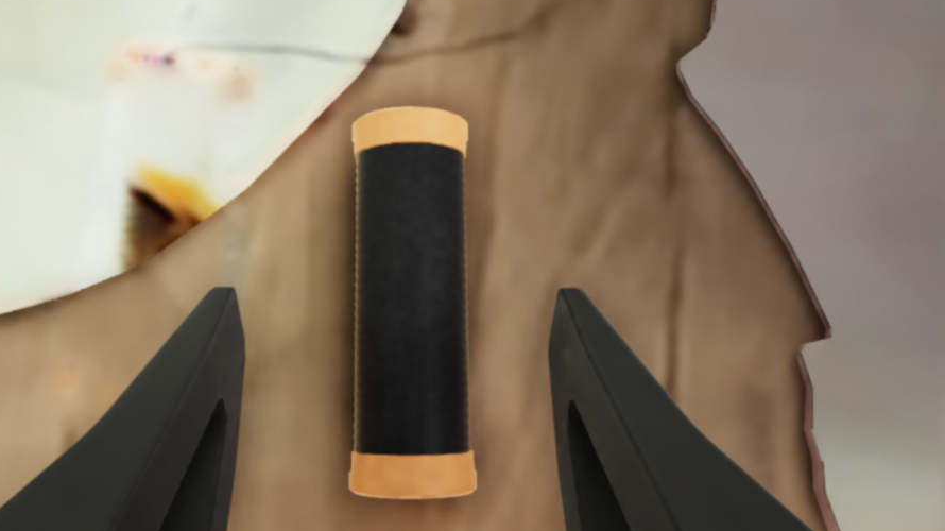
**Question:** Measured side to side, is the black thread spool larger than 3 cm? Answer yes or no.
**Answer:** No.

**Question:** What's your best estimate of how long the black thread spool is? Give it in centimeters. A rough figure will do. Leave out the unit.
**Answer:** 6

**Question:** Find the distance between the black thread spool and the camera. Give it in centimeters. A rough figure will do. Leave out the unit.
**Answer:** 12

